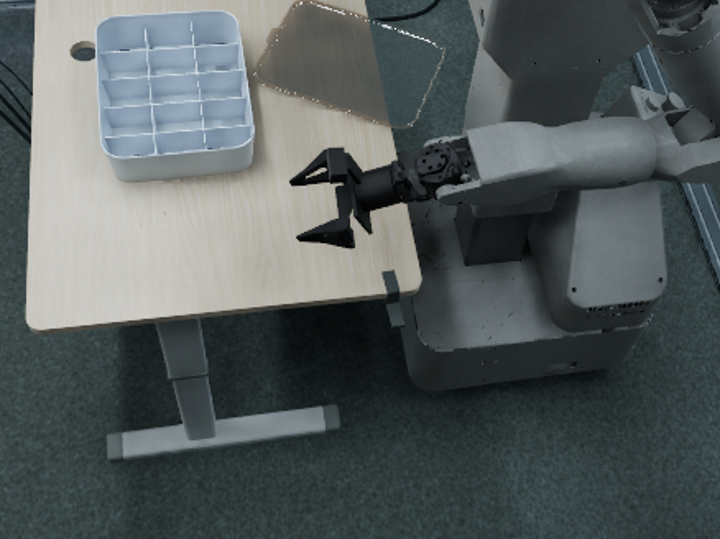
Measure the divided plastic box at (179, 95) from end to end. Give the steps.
Actual span: about 24.4 cm
Edge pixels: (97, 100), (248, 91)
Span in pixels = sqrt((248 - 97)^2 + (100 - 91)^2) = 151 px
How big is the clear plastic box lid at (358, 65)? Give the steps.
Actual span: about 32.2 cm
Edge pixels: (268, 35), (433, 90)
Span in pixels = sqrt((433 - 268)^2 + (90 - 35)^2) = 174 px
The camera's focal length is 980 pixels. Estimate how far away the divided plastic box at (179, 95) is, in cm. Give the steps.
Distance from the camera = focal length * actual span / span in pixels = 980 * 24.4 / 151 = 158.4 cm
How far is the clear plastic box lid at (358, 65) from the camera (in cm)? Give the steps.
Distance from the camera = focal length * actual span / span in pixels = 980 * 32.2 / 174 = 181.4 cm
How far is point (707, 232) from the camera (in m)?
2.470
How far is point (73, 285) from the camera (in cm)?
149.0
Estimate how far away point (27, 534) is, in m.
1.856
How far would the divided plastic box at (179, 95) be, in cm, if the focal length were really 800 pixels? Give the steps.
Distance from the camera = focal length * actual span / span in pixels = 800 * 24.4 / 151 = 129.3 cm
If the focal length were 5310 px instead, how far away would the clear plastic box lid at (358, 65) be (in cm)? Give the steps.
Distance from the camera = focal length * actual span / span in pixels = 5310 * 32.2 / 174 = 982.7 cm
